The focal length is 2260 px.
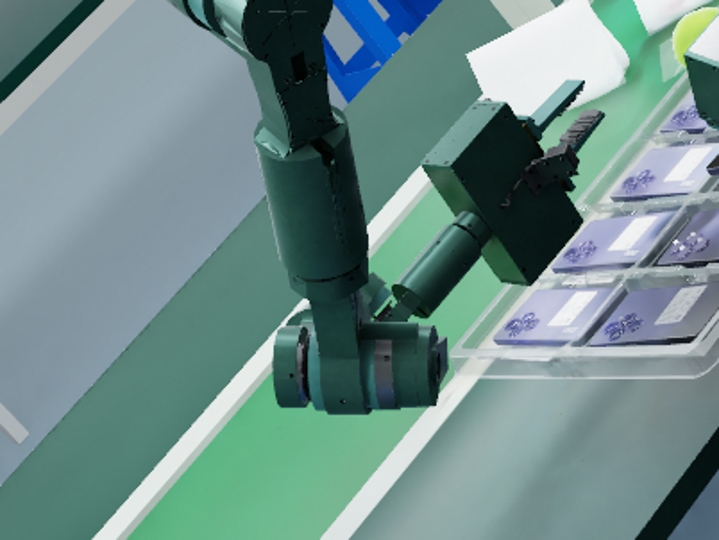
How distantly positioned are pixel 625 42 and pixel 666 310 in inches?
31.28

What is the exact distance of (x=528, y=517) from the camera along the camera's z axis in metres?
2.033

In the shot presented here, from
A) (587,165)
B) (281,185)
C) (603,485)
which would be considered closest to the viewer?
(281,185)

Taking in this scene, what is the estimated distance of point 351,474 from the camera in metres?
2.390

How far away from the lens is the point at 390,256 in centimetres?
282.6

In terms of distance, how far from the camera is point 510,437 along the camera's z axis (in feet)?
7.166

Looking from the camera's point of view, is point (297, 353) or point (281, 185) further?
point (297, 353)

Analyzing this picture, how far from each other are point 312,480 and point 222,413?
0.337 m

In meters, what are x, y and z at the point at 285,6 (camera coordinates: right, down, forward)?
(-0.049, -0.173, 1.484)

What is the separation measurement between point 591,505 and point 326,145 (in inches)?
21.75

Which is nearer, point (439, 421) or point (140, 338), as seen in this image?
point (439, 421)

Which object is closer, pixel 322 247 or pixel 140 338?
pixel 322 247

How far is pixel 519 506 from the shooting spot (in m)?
2.061

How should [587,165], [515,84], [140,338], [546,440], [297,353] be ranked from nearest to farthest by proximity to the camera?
[297,353], [546,440], [587,165], [515,84], [140,338]

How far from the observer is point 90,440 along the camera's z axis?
3.021 meters

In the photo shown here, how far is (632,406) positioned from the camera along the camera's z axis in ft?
6.775

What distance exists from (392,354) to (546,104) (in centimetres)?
48.5

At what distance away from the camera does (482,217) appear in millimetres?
2033

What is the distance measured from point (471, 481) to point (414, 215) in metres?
0.771

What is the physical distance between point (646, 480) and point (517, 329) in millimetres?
411

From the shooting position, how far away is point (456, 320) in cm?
252.3

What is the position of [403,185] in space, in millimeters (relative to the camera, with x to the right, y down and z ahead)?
(58, -112, 2975)

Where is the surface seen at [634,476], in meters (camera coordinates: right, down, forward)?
(0.238, 0.179, 1.963)
